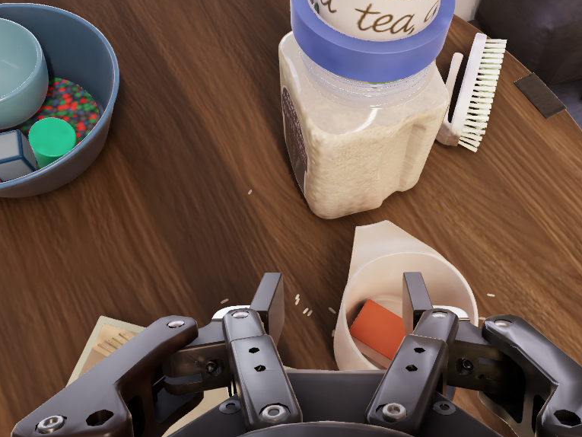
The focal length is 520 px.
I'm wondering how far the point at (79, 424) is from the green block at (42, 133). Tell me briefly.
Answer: approx 31.0 cm
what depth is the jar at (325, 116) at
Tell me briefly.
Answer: Roughly 32.3 cm.
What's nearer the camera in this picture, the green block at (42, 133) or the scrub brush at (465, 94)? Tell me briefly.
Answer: The nearer one is the green block.
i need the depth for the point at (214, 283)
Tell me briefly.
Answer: Maybe 41.0 cm.
